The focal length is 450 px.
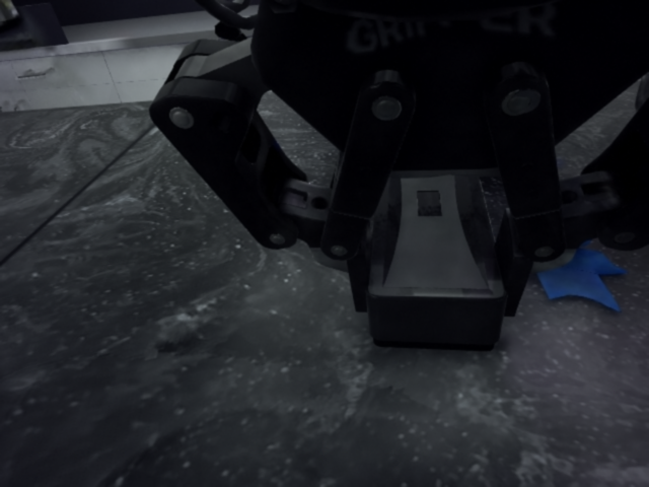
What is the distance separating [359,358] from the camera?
0.170 meters

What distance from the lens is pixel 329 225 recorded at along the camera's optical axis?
132 mm

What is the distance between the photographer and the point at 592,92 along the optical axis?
0.299 feet

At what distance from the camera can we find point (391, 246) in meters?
0.177

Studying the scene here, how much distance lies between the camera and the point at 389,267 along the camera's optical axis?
0.547ft

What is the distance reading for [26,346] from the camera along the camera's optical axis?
195mm

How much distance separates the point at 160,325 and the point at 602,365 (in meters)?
0.174

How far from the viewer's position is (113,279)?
227 mm

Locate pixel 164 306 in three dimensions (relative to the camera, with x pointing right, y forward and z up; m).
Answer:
(-0.073, 0.206, -0.029)

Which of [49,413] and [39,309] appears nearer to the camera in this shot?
[49,413]

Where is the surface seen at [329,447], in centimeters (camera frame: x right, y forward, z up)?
(0.1, 14.3, -6.5)

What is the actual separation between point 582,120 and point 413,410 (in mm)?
101

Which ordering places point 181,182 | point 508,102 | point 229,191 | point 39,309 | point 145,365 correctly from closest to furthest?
point 508,102
point 229,191
point 145,365
point 39,309
point 181,182

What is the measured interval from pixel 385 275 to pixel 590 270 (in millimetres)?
96

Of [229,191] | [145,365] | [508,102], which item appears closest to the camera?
[508,102]

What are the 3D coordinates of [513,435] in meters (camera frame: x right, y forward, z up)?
(0.059, 0.139, -0.060)

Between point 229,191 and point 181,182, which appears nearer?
point 229,191

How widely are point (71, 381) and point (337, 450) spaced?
11.0 cm

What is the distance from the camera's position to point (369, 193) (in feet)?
0.370

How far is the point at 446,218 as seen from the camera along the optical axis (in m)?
0.188

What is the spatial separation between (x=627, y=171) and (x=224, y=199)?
11.7 centimetres

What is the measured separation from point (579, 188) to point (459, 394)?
76 mm

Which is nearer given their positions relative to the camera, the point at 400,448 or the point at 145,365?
the point at 400,448
